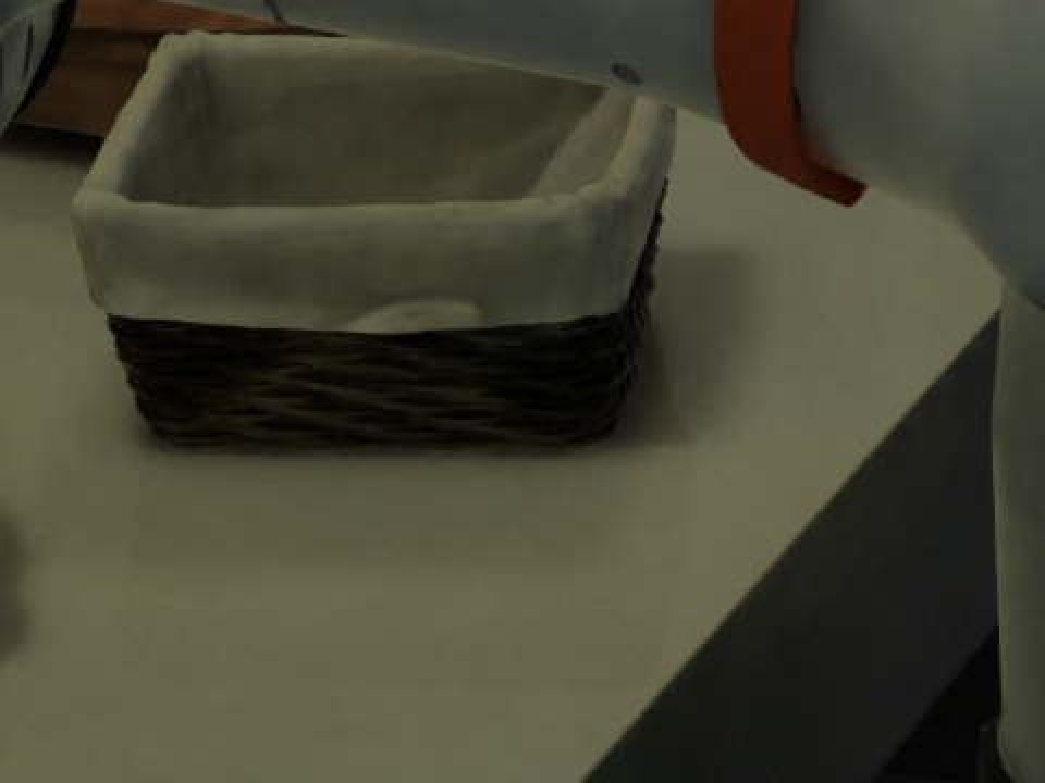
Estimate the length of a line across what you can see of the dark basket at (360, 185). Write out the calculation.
Real size ≈ 18.8 cm
Edge pixels: (76, 234), (655, 258)
Size in pixels = √((655 - 76)² + (258 - 234)²) = 579 px
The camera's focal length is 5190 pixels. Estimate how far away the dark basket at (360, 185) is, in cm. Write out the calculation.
Depth = focal length × real size / size in pixels = 5190 × 18.8 / 579 = 168.5 cm
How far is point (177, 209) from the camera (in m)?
1.672
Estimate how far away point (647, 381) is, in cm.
173.5
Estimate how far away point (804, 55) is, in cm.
102.2
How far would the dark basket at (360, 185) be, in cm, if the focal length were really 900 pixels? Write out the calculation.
Depth = focal length × real size / size in pixels = 900 × 18.8 / 579 = 29.2 cm
